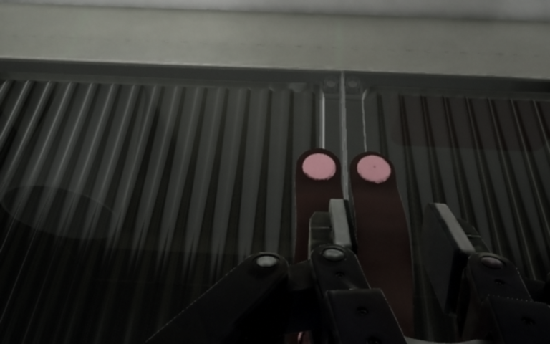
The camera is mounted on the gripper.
Where along the depth axis is the spot at pixel (546, 295), counting from the camera (cm)? Number only.
11.4
Distance, the spot at pixel (316, 301) to the spot at pixel (341, 299) (cm)? Number only.
2.4
What's the difference between how far the spot at pixel (506, 68) is and how far the spot at pixel (341, 299) is from the camera (cm)? Number only.
14.5
Find the distance between the spot at pixel (394, 273) and the camera. (Unit: cm) Number only.
16.8
Which of the spot at pixel (418, 342) and the spot at pixel (316, 301) is at the greater distance from the camera?
spot at pixel (316, 301)
What's the distance to the spot at pixel (201, 50) from the camera position (cm)? Number only.
25.0
Based on this photo, what's the distance between the spot at pixel (394, 273) and the spot at pixel (418, 342) (cm)? Number only.
7.4
I'm wondering how far the spot at pixel (201, 50) is from the spot at pixel (546, 295). (Unit: cm) Number only.
20.0
